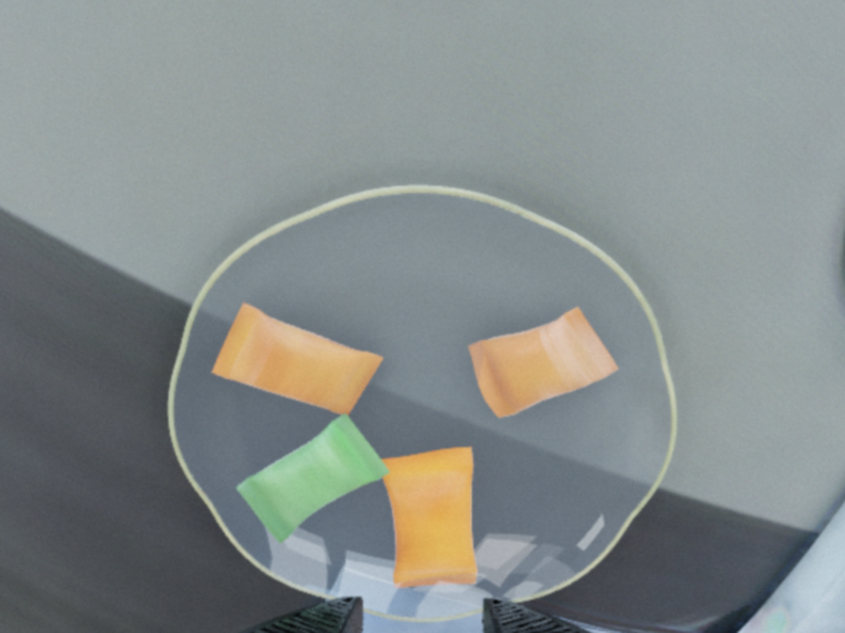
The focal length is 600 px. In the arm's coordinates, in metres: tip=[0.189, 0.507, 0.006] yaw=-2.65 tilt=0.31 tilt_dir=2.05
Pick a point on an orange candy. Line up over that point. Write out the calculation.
Orange candy: at (445, 543)
Going straight down, the gripper lands at: (424, 549)
Offset right in the picture ≈ 0.007 m
Offset up in the picture ≈ 0.002 m
Picture right, in the arm's axes = (cos(yaw), sin(yaw)) = (cos(-2.65), sin(-2.65)) = (-0.882, -0.472)
Picture up, in the arm's axes = (-sin(yaw), cos(yaw)) = (0.472, -0.882)
Move = offset right * picture right + offset up * picture up = 0.007 * (-0.882, -0.472) + 0.002 * (0.472, -0.882) = (-0.005, -0.005) m
Target = tip + move = (0.189, 0.507) + (-0.005, -0.005) = (0.184, 0.502) m
Distance to move = sqrt((-0.005)^2 + (-0.005)^2) = 0.007 m
Lined up before the move (within 0.02 m)? 0.007 < 0.02, so yes
